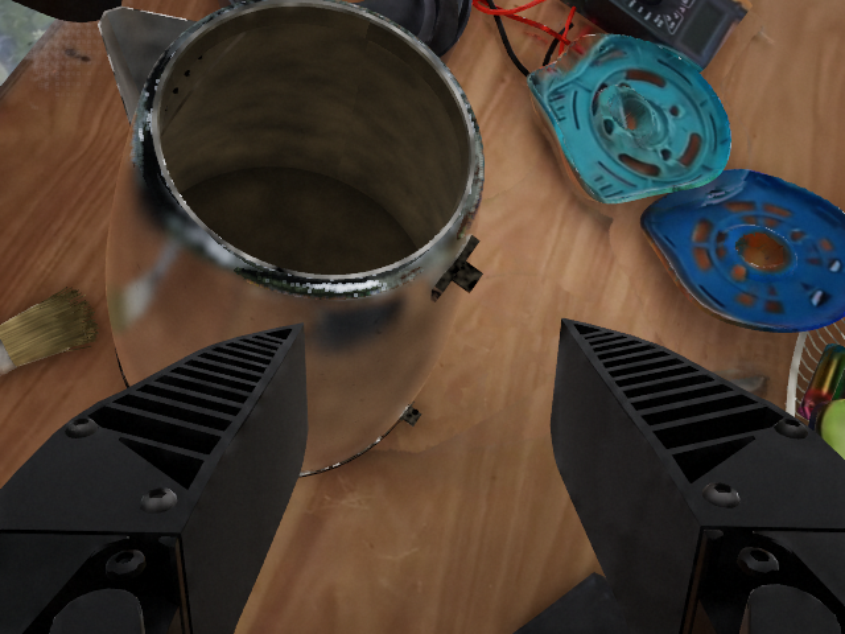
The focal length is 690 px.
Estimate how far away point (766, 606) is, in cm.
6.0
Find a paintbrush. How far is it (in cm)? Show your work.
Location: (57, 332)
Edges: (34, 305), (51, 355)
Apparent size = sqrt((51 - 34)^2 + (355 - 305)^2) = 53 px
Actual size: about 2.5 cm
Depth = focal length * actual size / apparent size = 690 * 2.5 / 53 = 32.5 cm
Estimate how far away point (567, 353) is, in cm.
12.4
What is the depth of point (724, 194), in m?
0.454
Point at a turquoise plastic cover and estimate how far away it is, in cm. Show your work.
Location: (621, 98)
Edges: (590, 34), (672, 191)
Apparent size = sqrt((672 - 590)^2 + (191 - 34)^2) = 177 px
Actual size: about 11.6 cm
Depth = focal length * actual size / apparent size = 690 * 11.6 / 177 = 45.2 cm
